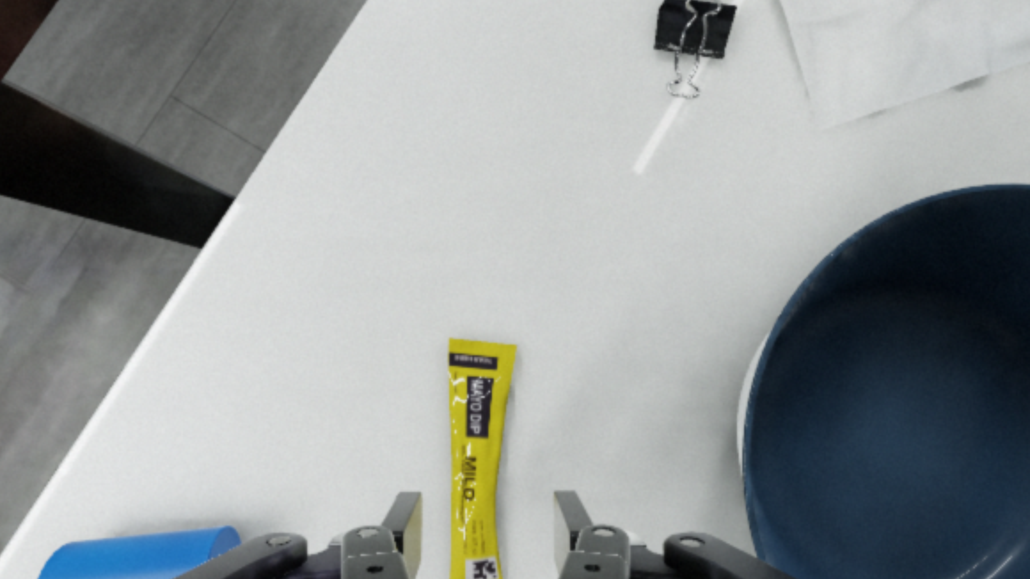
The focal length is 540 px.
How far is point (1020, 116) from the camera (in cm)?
24.1
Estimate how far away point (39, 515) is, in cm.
22.1
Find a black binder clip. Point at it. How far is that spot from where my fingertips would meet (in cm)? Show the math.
Where the fingertips would meet: pixel (488, 522), depth ≈ 17.3 cm
Black binder clip: pixel (691, 36), depth ≈ 23.8 cm
Forward = object depth − fingertip depth = 23.8 − 17.3 = 6.5 cm
Right of the fingertips ≈ 8.9 cm
Down from the fingertips ≈ -18.3 cm
Total distance = √(forward² + right² + down²) = √(6.5² + 8.9² + (-18.3)²) = 21.4 cm
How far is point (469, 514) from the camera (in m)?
0.21
